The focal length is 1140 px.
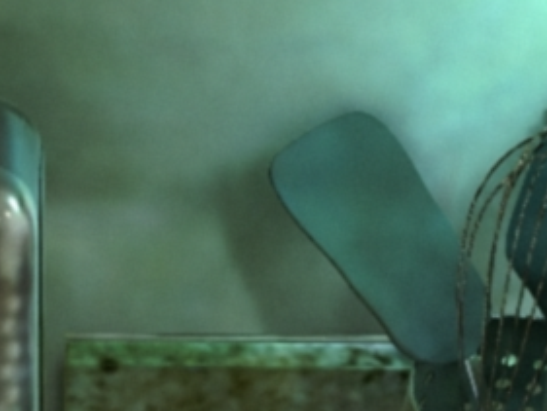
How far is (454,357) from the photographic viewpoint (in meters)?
0.49

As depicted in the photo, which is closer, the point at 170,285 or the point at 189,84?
the point at 189,84

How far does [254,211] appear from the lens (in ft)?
1.86

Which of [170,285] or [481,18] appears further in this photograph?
[170,285]

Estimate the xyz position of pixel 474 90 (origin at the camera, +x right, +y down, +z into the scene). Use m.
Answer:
(0.095, -0.054, 0.543)

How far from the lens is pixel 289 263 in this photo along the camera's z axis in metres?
0.59

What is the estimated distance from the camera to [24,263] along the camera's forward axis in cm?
38.6

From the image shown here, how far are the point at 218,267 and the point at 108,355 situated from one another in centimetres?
7.4

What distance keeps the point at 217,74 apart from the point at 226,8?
0.03 metres

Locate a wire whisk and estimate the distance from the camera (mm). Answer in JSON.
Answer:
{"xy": [460, 336], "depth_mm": 473}

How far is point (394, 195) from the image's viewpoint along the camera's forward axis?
0.52 metres

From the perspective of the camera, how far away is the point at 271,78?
1.731ft

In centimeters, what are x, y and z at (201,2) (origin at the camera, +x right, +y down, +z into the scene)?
(-3.1, -8.8, 50.4)

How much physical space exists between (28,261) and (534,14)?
266mm

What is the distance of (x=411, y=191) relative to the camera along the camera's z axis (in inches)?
20.72

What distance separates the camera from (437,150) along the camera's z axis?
0.56 meters

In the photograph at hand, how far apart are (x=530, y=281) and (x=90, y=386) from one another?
0.23 meters

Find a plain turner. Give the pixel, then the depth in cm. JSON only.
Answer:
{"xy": [324, 191], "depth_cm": 50.0}
